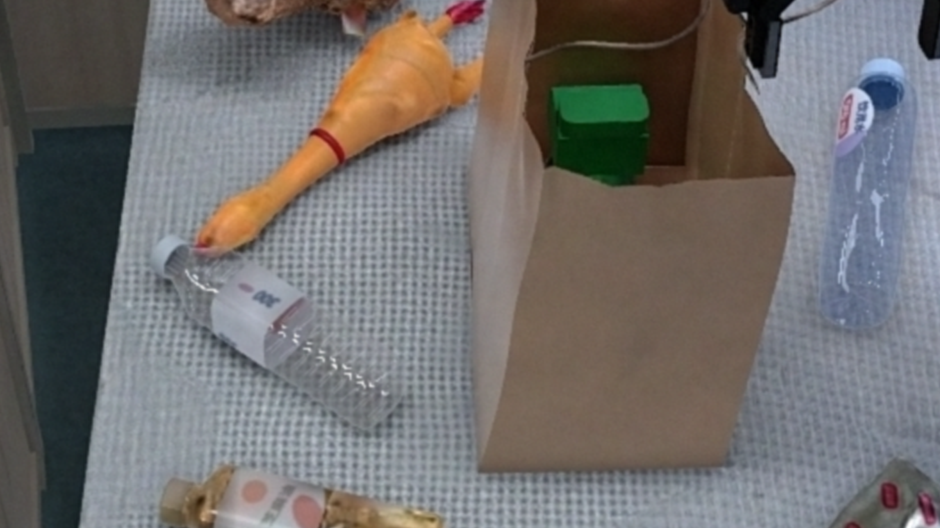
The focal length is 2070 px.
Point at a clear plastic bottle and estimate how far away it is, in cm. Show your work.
Location: (334, 363)
Endpoints: (169, 255), (397, 404)
Size in the image = √((397 − 169)² + (404 − 255)²) = 272 px
True size ≈ 19.8 cm
Depth = focal length × true size ÷ size in the image = 2070 × 19.8 ÷ 272 = 150.7 cm
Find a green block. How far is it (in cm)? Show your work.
Location: (580, 145)
Endpoints: (549, 131), (648, 131)
Size in the image = 648 − 549 = 99 px
True size ≈ 7.1 cm
Depth = focal length × true size ÷ size in the image = 2070 × 7.1 ÷ 99 = 148.5 cm
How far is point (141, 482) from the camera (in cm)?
138.2
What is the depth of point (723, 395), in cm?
132.2
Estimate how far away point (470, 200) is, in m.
1.523
